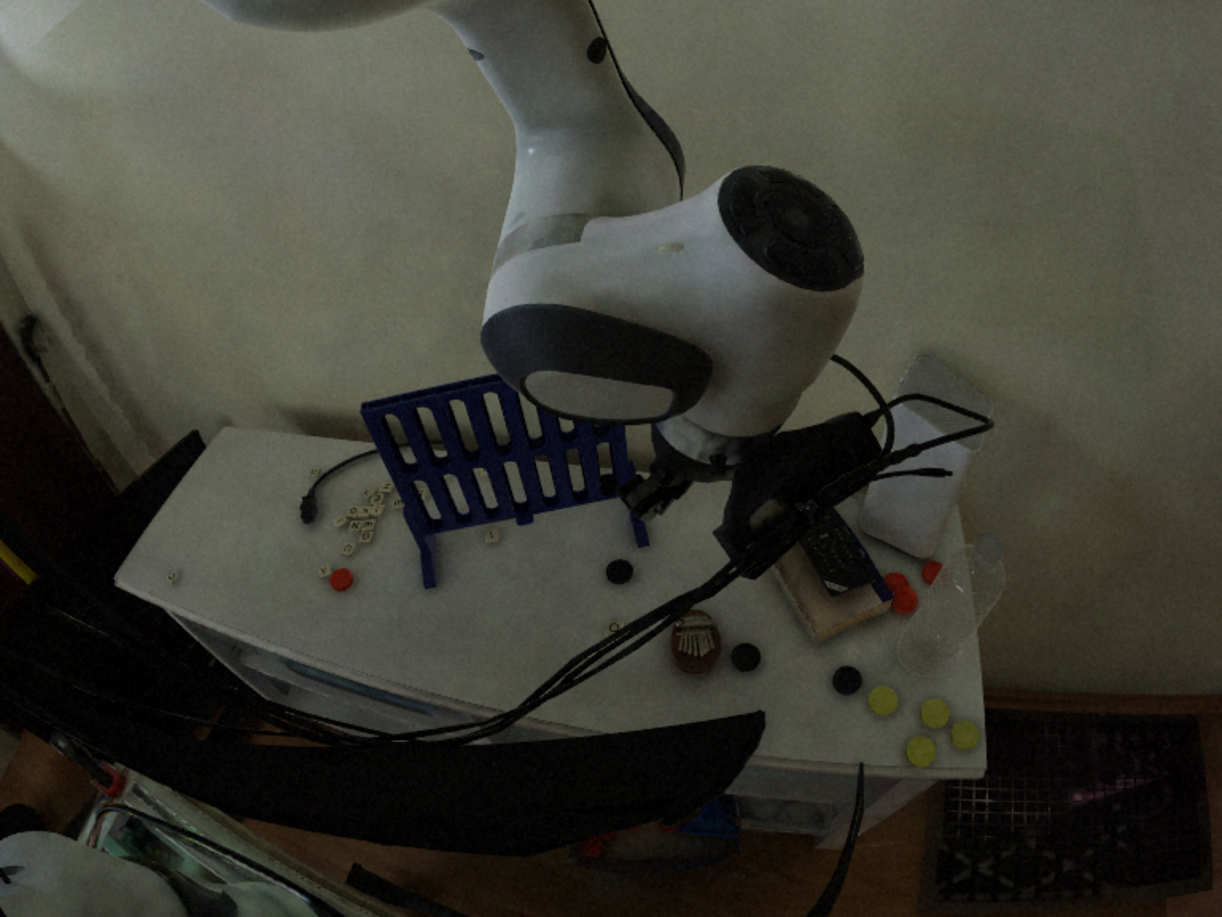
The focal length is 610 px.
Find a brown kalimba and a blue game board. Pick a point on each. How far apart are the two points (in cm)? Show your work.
Brown kalimba: pixel (692, 629), depth ≈ 61.6 cm
Blue game board: pixel (521, 444), depth ≈ 63.5 cm
Offset across the image ≈ 26.2 cm
Depth offset = 63.5 − 61.6 = 1.9 cm
Distance = √(offset across the image² + depth offset²) = √(26.2² + 1.9²) = 26.3 cm
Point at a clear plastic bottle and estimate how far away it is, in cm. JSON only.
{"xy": [976, 588], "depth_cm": 45.0}
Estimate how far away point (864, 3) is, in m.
0.39
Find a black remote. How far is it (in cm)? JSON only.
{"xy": [823, 550], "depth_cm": 63.4}
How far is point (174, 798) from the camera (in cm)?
38.4
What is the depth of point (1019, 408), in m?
0.62
